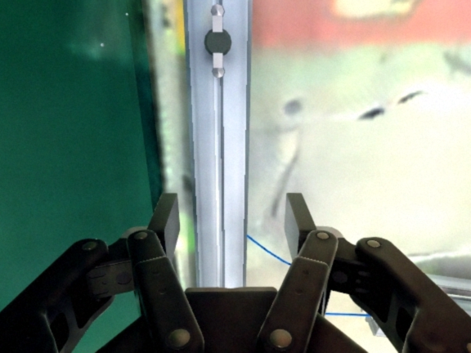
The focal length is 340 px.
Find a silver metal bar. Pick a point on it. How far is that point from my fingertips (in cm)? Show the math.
Where the fingertips would meet: pixel (232, 208), depth ≈ 18.3 cm
Silver metal bar: pixel (213, 73), depth ≈ 14.8 cm
Ahead = object depth - fingertip depth = 14.8 - 18.3 = -3.5 cm
Right of the fingertips ≈ -0.8 cm
Down from the fingertips ≈ -6.3 cm
Straight-line distance = sqrt(ahead^2 + right^2 + down^2) = sqrt((-3.5)^2 + (-0.8)^2 + (-6.3)^2) = 7.3 cm
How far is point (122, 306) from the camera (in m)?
0.258
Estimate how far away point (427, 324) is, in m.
0.091
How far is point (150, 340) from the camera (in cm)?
9.0
